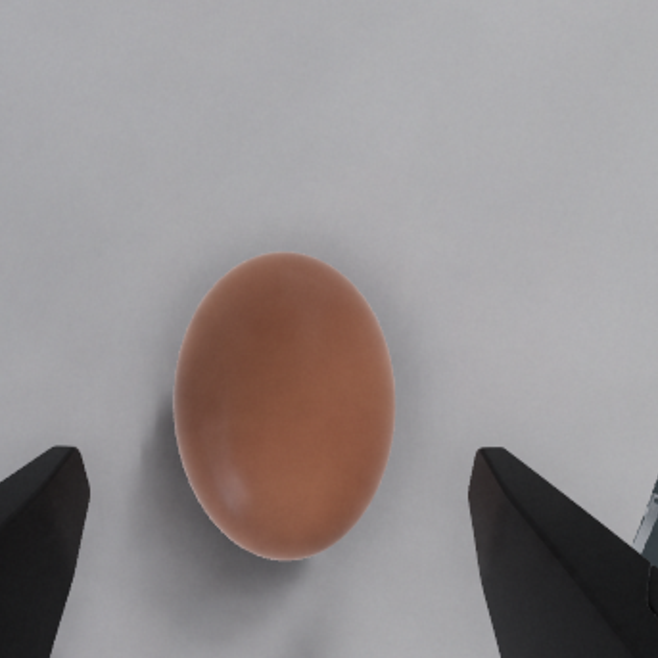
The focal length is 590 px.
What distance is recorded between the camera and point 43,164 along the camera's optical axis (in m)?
0.129

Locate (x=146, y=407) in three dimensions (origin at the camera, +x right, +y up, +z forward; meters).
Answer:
(-0.041, -0.017, 0.127)

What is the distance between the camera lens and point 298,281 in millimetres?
98

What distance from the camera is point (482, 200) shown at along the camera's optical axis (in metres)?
0.142

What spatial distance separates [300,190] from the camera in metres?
0.136

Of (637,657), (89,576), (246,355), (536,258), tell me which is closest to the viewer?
(637,657)

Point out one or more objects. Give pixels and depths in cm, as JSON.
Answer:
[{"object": "brown egg", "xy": [305, 334], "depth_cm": 9.3}]

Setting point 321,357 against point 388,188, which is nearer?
point 321,357

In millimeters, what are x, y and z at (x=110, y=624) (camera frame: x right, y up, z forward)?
(-52, -70, 121)

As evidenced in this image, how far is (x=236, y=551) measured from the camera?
0.415 feet

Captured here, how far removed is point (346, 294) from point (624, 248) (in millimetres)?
91

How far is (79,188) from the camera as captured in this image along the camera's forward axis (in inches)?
5.12

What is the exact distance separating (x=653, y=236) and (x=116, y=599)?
0.556 feet

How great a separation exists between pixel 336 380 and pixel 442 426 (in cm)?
5.2

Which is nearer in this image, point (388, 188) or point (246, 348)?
point (246, 348)

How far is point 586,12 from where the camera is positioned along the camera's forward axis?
0.153 m

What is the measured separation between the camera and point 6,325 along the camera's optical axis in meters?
0.125

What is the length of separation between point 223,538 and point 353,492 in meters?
0.046
